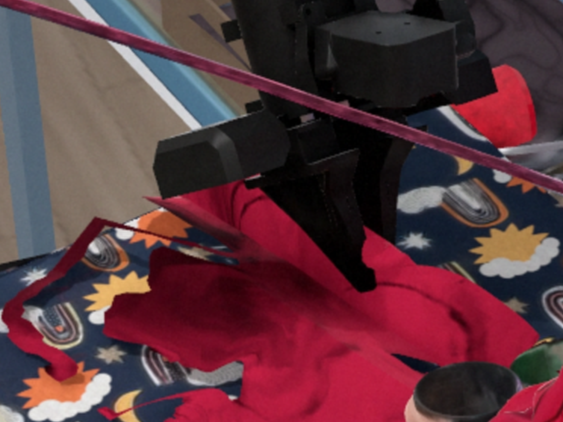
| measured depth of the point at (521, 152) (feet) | 6.0 |
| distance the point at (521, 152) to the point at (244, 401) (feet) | 1.3 |
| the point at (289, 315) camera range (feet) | 5.0 |
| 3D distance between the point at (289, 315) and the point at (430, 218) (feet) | 0.4 |
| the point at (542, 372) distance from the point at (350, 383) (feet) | 0.5 |
